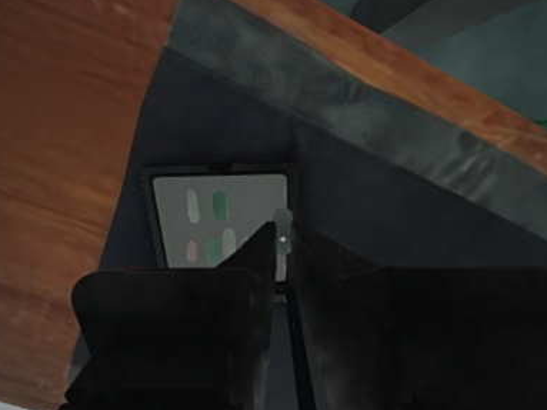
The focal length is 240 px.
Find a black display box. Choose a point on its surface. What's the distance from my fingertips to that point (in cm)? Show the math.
Where the fingertips would meet: pixel (282, 233), depth ≈ 11.1 cm
Black display box: pixel (262, 189), depth ≈ 14.0 cm
Forward = object depth − fingertip depth = 14.0 − 11.1 = 2.9 cm
Right of the fingertips ≈ -0.9 cm
Down from the fingertips ≈ -2.1 cm
Total distance = √(forward² + right² + down²) = √(2.9² + (-0.9)² + (-2.1)²) = 3.7 cm
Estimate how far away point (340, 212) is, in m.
0.156
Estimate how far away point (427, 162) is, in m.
0.145
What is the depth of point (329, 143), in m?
0.142
